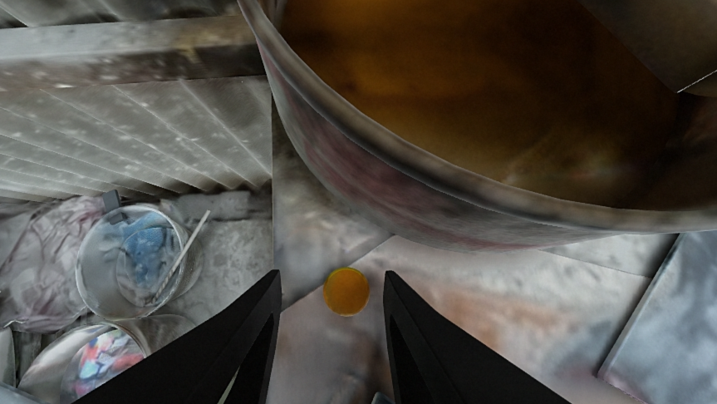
Is it the case that the orange bottle cap near 355,294 is closer to the camera than the point at 304,81? Yes or no?
No.
What distance is the point at 459,303 from the camera at?
Approx. 12.5 centimeters.
Is the point at 616,312 located more distant from the camera compared to the point at 71,6? Yes or no?
No.
Say the depth of the point at 535,232.
Approx. 8.0 centimeters.
What distance is there between the orange bottle cap near 355,294 and the point at 616,312?
Approx. 9.9 centimeters.
How far does the point at 502,66 lie from the point of view of this shot?
Approx. 13.8 centimeters.
